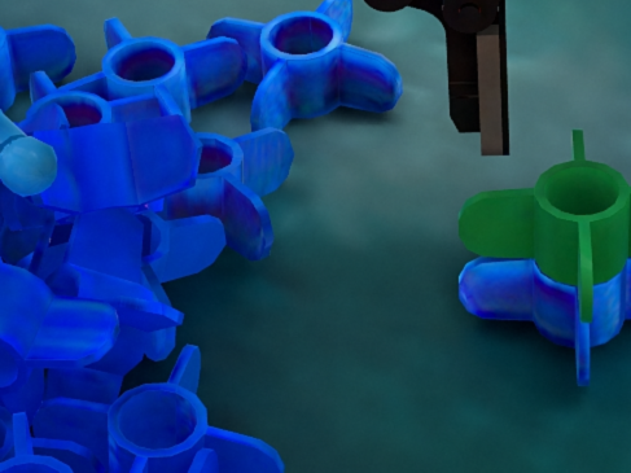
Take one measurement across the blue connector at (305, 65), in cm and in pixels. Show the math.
Actual size ≈ 2.8 cm
Endpoints: (292, 13), (318, 116)
Size in pixels = √((318 − 292)² + (116 − 13)²) = 106 px
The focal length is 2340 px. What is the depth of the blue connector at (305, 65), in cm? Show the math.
Depth = focal length × actual size / size in pixels = 2340 × 2.8 / 106 = 61.8 cm
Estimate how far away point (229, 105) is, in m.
0.625
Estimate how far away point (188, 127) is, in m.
0.533
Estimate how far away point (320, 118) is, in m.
0.620
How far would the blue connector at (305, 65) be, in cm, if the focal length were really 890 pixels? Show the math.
Depth = focal length × actual size / size in pixels = 890 × 2.8 / 106 = 23.5 cm
